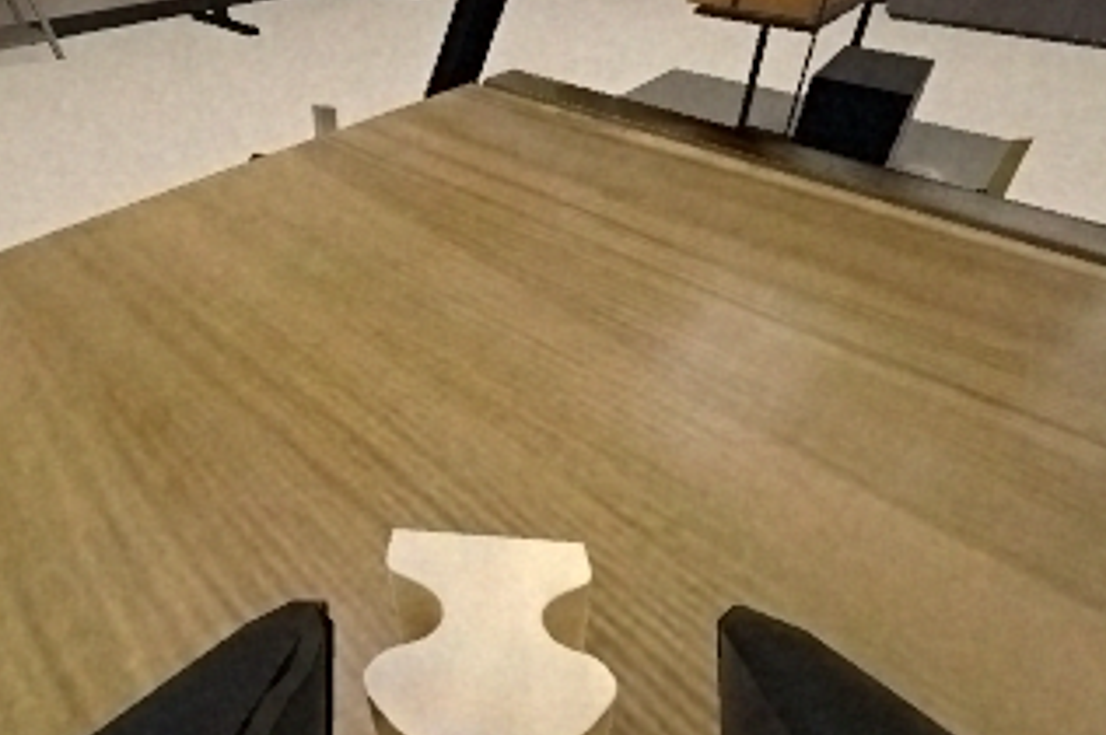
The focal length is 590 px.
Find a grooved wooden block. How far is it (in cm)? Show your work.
Position in the image: (449, 719)
Edge pixels: (371, 708), (612, 726)
Apparent span = sqrt((612 - 371)**2 + (726 - 708)**2) = 242 px
Physical span ~ 3.2 cm
Distance = focal length * physical span / apparent span = 590 * 3.2 / 242 = 7.8 cm
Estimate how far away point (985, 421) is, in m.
0.17
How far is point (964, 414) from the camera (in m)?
0.18
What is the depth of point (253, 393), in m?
0.18
